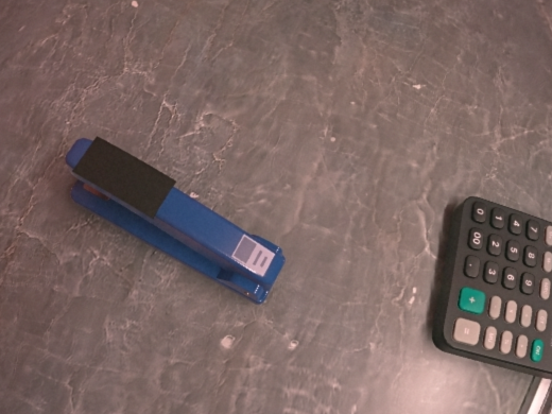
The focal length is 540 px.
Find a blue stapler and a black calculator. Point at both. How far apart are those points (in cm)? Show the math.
Blue stapler: pixel (164, 223), depth ~ 32.4 cm
Black calculator: pixel (524, 268), depth ~ 35.4 cm
Gap in the image plane ~ 25.6 cm
Depth gap = 35.4 - 32.4 = 3.0 cm
Total distance = sqrt(gap in the image plane**2 + depth gap**2) = sqrt(25.6**2 + 3.0**2) = 25.8 cm
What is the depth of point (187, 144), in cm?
39.1
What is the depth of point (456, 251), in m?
0.36
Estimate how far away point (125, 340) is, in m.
0.34
